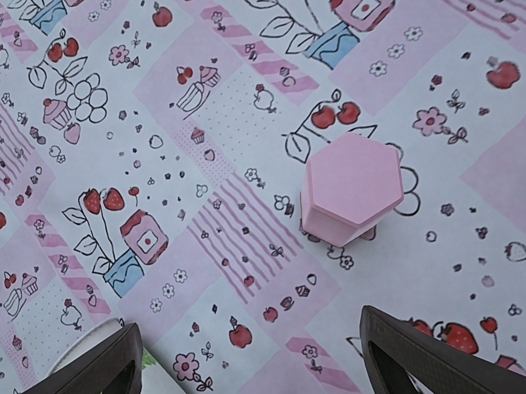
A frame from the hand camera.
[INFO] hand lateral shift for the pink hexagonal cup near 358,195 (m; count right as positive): 0.059
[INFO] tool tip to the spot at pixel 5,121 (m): 0.438
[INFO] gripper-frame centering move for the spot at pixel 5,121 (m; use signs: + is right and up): -0.305, 0.075
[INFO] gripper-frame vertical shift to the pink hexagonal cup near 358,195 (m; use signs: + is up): 0.037
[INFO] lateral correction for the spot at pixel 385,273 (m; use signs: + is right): 0.119
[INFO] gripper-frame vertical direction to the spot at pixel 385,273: down
